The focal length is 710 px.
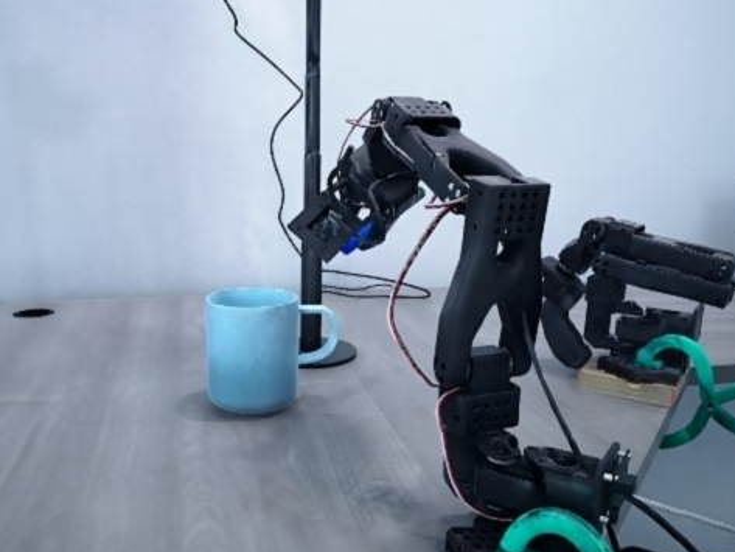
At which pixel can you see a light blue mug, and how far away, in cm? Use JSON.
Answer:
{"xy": [255, 322], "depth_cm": 68.2}

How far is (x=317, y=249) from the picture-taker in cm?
59.8

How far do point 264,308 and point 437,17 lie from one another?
77.7 centimetres

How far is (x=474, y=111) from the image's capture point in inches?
51.31

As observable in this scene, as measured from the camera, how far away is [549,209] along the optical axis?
1.378 m

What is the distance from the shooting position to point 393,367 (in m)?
0.870

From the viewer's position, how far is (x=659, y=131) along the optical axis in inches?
55.27

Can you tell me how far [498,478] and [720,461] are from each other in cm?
136.8

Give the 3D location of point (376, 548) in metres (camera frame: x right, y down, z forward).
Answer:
(0.006, 0.187, 0.486)

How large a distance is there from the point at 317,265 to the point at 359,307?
0.304 m

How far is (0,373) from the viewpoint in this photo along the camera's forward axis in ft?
2.679

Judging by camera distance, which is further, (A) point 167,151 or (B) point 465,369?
(A) point 167,151

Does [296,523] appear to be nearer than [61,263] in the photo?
Yes

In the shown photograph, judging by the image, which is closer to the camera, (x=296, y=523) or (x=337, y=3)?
(x=296, y=523)

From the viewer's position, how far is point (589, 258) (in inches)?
32.91

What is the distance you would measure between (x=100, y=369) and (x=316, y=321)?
26.3 centimetres

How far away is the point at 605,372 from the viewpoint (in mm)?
809

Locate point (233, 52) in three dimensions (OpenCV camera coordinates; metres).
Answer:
(-0.219, -0.367, 1.182)
